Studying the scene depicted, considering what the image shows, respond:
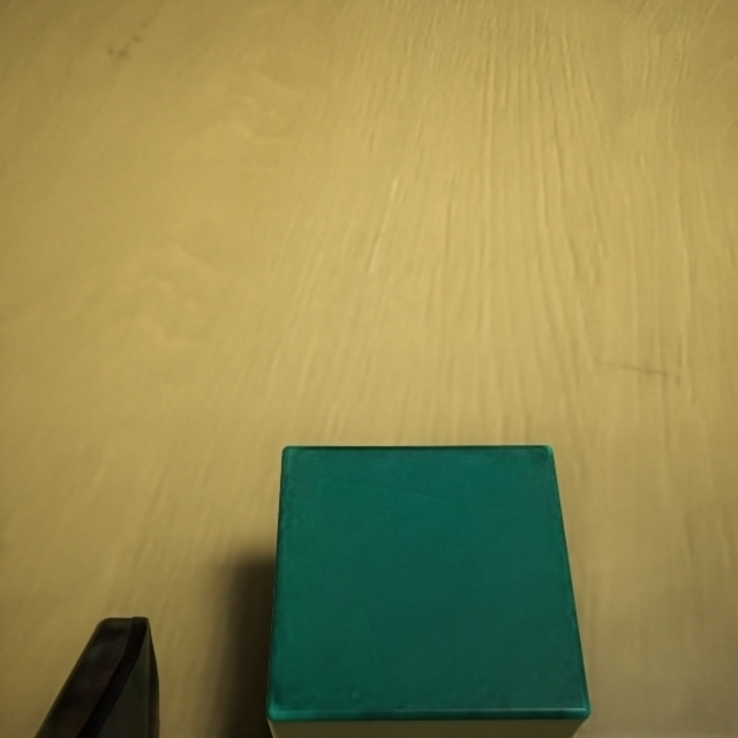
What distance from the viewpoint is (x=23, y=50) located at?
319 millimetres

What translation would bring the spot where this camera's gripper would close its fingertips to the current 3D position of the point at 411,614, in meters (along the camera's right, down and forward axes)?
(-0.006, 0.000, 0.007)

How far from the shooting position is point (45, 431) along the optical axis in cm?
22.3

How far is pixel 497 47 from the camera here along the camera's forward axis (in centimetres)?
32.3

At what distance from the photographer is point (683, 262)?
0.853 ft

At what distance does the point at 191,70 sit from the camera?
1.026 feet

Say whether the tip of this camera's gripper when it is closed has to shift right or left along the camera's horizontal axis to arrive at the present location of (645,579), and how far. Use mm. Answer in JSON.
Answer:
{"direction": "right", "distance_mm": 50}

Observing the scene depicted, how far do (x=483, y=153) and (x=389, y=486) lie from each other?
163 mm

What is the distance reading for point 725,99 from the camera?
1.004 feet

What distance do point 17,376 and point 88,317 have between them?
0.99 inches

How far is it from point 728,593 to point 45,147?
24.1cm

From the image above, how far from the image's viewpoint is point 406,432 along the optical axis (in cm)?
22.4

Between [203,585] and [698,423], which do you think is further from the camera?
[698,423]

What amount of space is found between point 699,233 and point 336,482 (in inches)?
6.47

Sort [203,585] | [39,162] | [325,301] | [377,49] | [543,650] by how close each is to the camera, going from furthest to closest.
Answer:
1. [377,49]
2. [39,162]
3. [325,301]
4. [203,585]
5. [543,650]

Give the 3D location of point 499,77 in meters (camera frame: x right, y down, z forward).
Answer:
(0.047, -0.103, 0.312)

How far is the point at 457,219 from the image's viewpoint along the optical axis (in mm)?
270

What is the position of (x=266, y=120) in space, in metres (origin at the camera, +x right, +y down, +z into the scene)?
(-0.034, -0.084, 0.297)

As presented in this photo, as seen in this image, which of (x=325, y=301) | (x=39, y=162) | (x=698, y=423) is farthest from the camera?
(x=39, y=162)

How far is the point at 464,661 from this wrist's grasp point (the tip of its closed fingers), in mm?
7

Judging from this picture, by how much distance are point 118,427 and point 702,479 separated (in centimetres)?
14.7

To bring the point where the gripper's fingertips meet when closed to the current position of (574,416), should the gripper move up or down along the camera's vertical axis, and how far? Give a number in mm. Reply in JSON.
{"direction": "up", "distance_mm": 28}

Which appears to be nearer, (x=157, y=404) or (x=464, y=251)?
(x=157, y=404)

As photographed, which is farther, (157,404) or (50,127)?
(50,127)

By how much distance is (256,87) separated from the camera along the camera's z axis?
308 mm

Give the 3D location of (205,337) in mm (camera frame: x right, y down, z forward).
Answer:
(-45, -9, 242)
